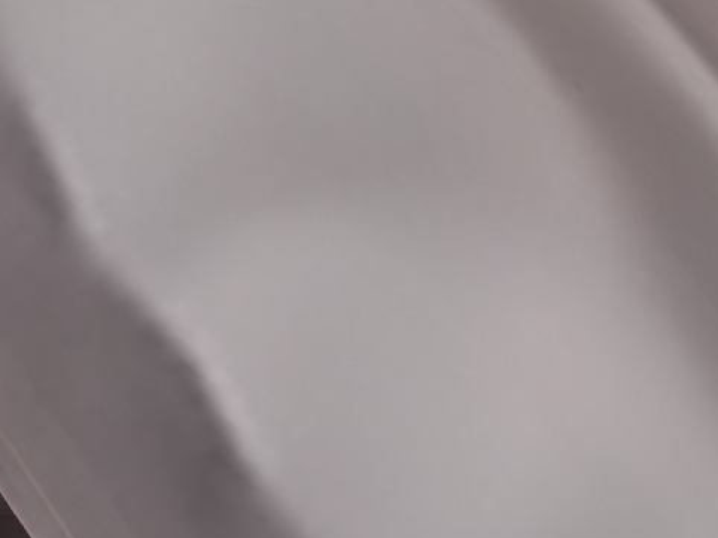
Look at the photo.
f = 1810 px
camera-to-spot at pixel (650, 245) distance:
16 cm
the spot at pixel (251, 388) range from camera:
14 cm
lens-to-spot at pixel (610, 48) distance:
18 cm
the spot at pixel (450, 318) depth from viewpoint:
15 cm
